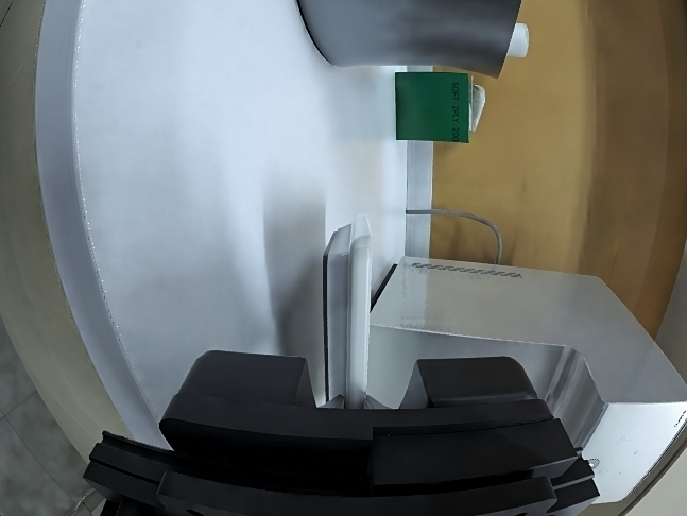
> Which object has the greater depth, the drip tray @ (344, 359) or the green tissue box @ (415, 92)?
the green tissue box
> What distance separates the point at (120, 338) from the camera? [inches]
roughly 3.6 inches
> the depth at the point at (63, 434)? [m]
roughly 0.587 metres
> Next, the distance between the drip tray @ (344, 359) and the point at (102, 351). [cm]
roughly 10.9 centimetres
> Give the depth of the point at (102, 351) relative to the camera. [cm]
roughly 10.3 centimetres
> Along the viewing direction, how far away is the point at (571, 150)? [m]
roughly 0.498 metres
